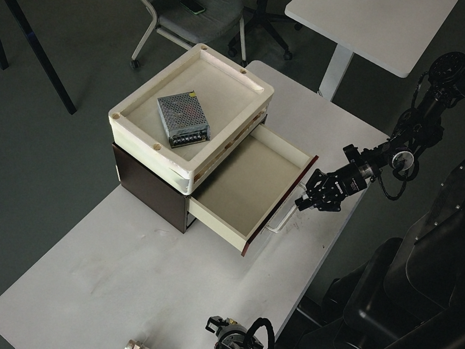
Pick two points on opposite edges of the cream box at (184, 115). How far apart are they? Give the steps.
Actual size ≈ 36.2 cm
Opposite edges: (140, 162), (235, 63)
Apparent size = √((235 − 140)² + (162 − 63)²) = 137 px
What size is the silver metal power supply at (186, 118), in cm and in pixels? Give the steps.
Actual size ≈ 10.0 cm
Opposite edges: (162, 124), (204, 114)
Apparent size = √((204 − 162)² + (124 − 114)²) = 43 px
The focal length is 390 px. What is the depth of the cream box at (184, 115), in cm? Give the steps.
Depth = focal length × actual size ÷ apparent size = 390 × 36.2 ÷ 137 = 103.1 cm
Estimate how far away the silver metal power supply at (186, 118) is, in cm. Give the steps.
Depth = focal length × actual size ÷ apparent size = 390 × 10.0 ÷ 43 = 90.7 cm
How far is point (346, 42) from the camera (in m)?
1.642
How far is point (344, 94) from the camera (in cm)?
254.2
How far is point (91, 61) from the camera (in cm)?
241.2
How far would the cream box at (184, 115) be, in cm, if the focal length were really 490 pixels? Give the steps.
Depth = focal length × actual size ÷ apparent size = 490 × 36.2 ÷ 137 = 129.5 cm
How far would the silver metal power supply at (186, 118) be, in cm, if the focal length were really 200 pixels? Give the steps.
Depth = focal length × actual size ÷ apparent size = 200 × 10.0 ÷ 43 = 46.5 cm
